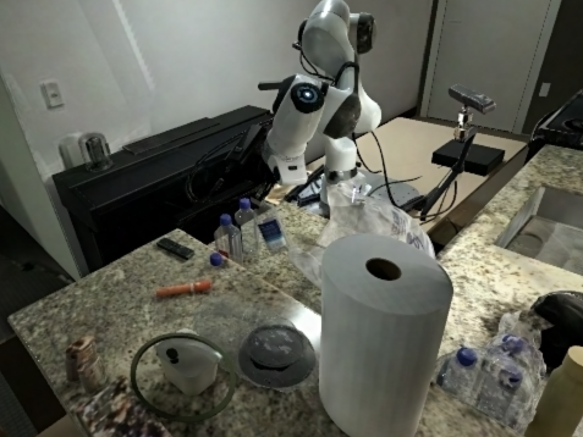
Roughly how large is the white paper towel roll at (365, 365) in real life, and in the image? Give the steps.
True span: about 31.2 cm
Endpoints: (348, 434), (397, 239)
Apparent span = sqrt((397 - 348)^2 + (434 - 239)^2) = 201 px
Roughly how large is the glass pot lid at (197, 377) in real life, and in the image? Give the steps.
True span: about 17.9 cm
Endpoints: (131, 377), (235, 377)
Apparent span = 235 - 131 = 104 px
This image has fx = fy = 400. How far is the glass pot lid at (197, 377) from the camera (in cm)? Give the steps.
Distance = focal length * true span / apparent span = 400 * 17.9 / 104 = 68.8 cm
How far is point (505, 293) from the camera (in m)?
1.03
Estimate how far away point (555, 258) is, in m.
1.36
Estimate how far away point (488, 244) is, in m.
1.21
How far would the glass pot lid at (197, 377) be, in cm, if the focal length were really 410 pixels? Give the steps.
Distance = focal length * true span / apparent span = 410 * 17.9 / 104 = 70.6 cm
